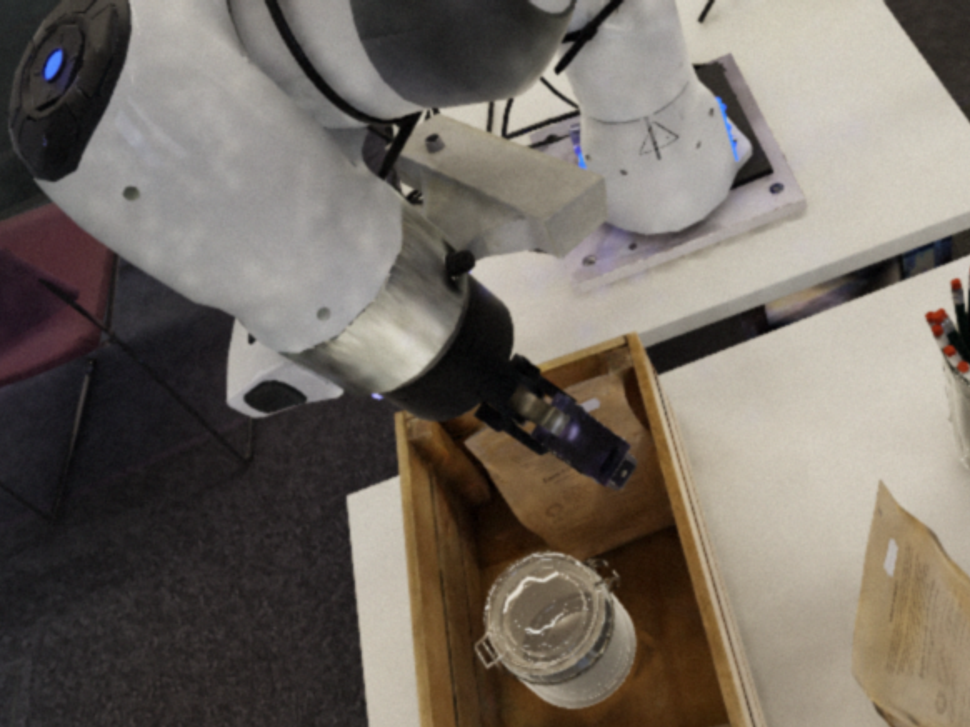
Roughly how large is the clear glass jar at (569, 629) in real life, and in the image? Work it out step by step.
Real span: about 12.7 cm
Edge pixels: (485, 607), (634, 646)
Apparent span = sqrt((634 - 485)^2 + (646 - 607)^2) = 154 px
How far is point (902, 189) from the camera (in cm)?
96.1
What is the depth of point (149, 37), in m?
0.32
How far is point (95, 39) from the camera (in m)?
0.32
